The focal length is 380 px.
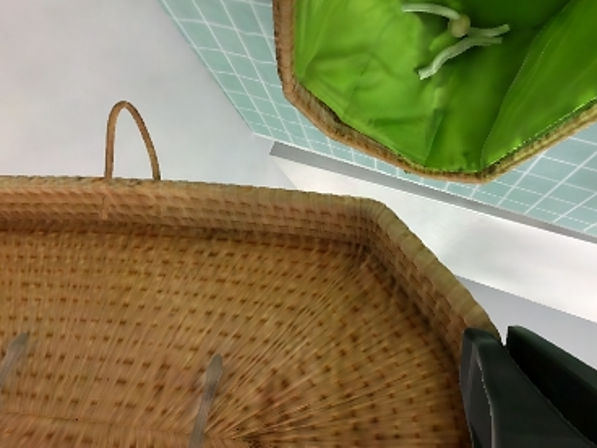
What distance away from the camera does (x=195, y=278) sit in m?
0.16

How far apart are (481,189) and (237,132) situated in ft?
1.32

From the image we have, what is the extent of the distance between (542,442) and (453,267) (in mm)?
1074

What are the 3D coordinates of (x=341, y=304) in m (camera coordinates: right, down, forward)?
(0.018, 0.030, 0.147)

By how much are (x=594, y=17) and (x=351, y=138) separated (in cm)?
15.2

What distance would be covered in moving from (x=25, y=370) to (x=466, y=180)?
246mm

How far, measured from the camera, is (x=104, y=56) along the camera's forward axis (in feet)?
1.28

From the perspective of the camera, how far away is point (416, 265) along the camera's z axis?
129 millimetres

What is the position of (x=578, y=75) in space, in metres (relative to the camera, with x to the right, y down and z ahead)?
(0.124, -0.066, 0.154)

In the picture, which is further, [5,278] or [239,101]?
[239,101]

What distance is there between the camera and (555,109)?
0.525ft

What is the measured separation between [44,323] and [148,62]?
367 mm

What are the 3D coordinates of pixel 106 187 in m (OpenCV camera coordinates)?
(-0.078, -0.016, 0.162)

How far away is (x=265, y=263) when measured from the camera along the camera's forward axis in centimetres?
16.0

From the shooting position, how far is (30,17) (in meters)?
0.32

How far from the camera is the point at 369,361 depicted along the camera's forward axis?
13.5cm

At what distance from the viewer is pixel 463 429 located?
12.1cm

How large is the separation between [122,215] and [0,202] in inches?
2.12

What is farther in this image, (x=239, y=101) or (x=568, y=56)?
(x=239, y=101)

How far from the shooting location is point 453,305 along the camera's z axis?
0.12m
